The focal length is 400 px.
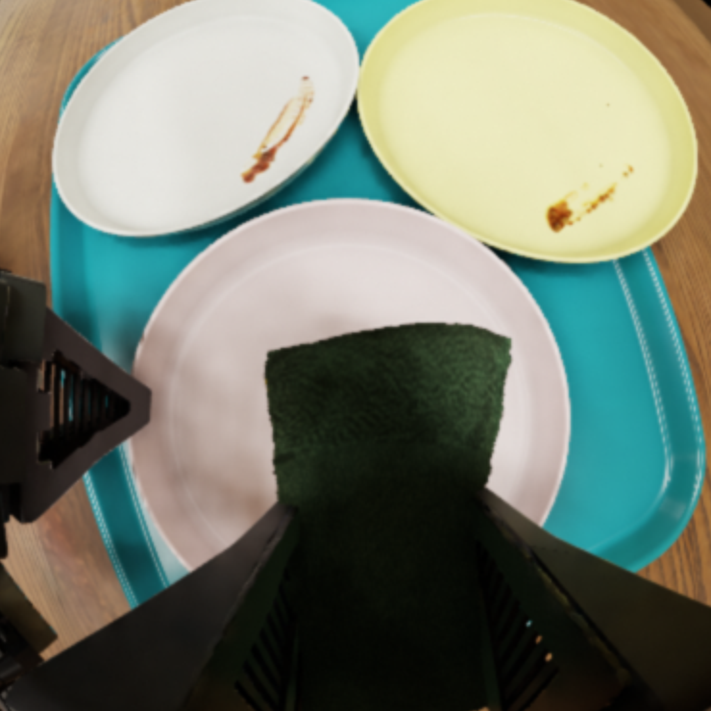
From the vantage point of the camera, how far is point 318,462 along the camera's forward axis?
0.085 meters

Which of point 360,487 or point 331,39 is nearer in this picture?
point 360,487

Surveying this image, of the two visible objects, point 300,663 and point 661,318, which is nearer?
point 300,663

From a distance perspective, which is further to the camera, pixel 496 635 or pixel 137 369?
pixel 137 369

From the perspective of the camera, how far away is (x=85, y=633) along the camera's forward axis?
16.3 centimetres

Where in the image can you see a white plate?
(173, 166)

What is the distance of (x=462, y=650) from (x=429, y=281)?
0.141m

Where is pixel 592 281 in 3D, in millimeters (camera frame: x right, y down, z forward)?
(119, -36, 174)

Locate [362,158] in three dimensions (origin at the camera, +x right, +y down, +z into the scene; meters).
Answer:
(0.003, -0.098, 0.183)

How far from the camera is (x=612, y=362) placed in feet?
0.558

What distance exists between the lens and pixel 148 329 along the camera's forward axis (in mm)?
153

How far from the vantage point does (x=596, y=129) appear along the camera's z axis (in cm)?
16.2

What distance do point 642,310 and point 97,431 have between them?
0.251 meters

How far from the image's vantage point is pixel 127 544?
157 mm

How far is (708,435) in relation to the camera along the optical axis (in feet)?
0.550

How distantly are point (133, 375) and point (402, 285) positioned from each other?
123 millimetres

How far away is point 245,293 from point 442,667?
158 millimetres

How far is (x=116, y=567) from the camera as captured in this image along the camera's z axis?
0.150m
